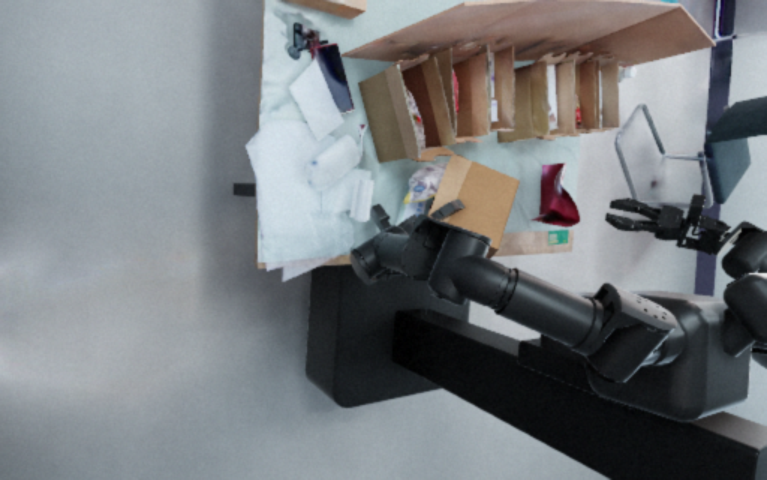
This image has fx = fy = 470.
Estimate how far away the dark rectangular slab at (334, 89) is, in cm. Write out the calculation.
Physical size ≈ 16.4 cm
Endpoints: (323, 45), (341, 114)
Apparent size = √((341 - 323)² + (114 - 45)²) = 71 px
Distance from the camera = focal length × physical size / apparent size = 470 × 16.4 / 71 = 108.6 cm
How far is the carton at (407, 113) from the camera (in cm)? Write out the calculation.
Physical size ≈ 22.9 cm
Endpoints: (395, 63), (420, 161)
Apparent size = √((420 - 395)² + (161 - 63)²) = 101 px
Distance from the camera = focal length × physical size / apparent size = 470 × 22.9 / 101 = 106.6 cm
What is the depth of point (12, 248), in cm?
125.4
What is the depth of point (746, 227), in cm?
120.5
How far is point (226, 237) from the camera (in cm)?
157.0
